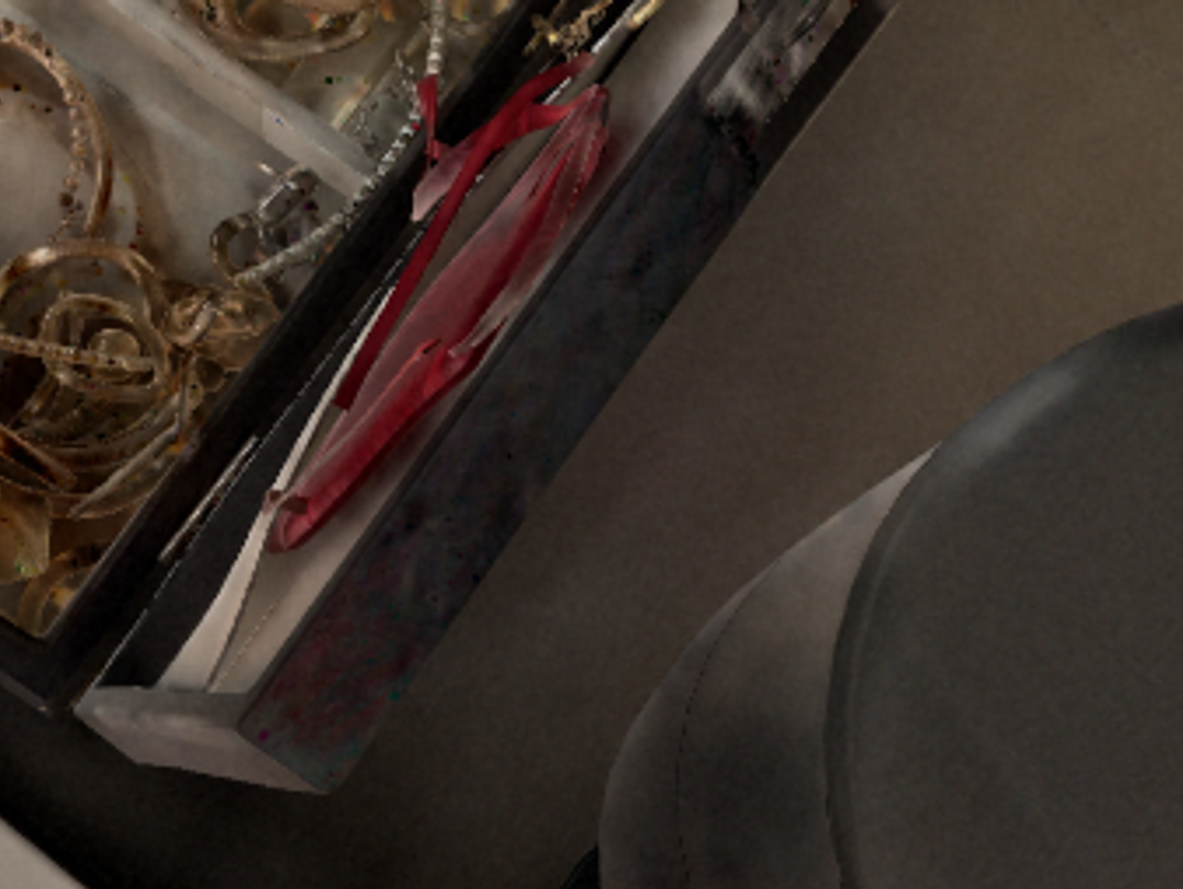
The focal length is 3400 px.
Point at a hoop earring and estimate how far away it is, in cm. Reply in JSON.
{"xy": [92, 124], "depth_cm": 54.2}
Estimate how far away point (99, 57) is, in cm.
55.3
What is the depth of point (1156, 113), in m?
0.588
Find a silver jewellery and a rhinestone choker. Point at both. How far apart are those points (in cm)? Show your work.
Silver jewellery: pixel (295, 190), depth ≈ 54.2 cm
Rhinestone choker: pixel (281, 264), depth ≈ 53.2 cm
Offset across the image ≈ 1.3 cm
Depth offset = 54.2 − 53.2 = 1.0 cm
Total distance = √(offset across the image² + depth offset²) = √(1.3² + 1.0²) = 1.6 cm
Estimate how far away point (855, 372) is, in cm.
57.2
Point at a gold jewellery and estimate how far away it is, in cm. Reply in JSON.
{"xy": [5, 547], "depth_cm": 52.3}
